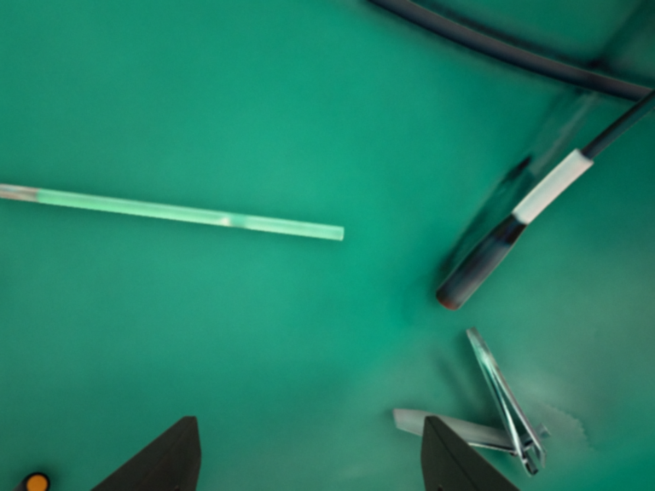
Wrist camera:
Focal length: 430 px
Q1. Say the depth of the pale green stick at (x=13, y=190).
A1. 114 mm

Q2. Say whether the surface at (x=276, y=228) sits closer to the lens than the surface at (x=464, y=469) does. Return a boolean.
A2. False

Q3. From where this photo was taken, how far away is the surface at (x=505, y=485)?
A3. 70 mm

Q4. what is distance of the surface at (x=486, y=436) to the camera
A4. 143 mm

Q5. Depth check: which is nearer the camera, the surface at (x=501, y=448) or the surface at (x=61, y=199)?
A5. The surface at (x=61, y=199)

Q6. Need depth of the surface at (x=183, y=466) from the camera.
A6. 91 mm

